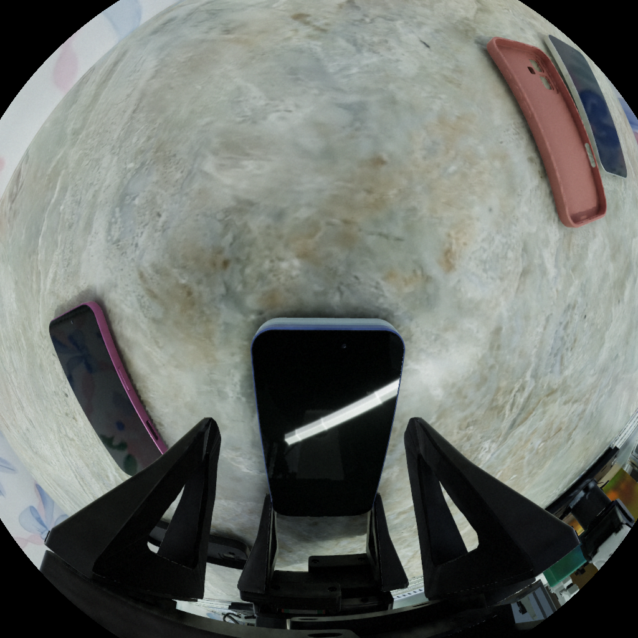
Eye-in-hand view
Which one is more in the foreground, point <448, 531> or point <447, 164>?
point <448, 531>

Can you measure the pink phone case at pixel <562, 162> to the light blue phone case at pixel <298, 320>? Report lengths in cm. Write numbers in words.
twenty-two centimetres

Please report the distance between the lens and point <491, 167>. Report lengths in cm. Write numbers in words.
eleven centimetres

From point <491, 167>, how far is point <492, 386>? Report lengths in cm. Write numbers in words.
fourteen centimetres

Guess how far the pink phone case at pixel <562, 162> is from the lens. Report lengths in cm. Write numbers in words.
ten centimetres

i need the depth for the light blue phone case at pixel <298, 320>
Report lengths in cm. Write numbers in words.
twelve centimetres

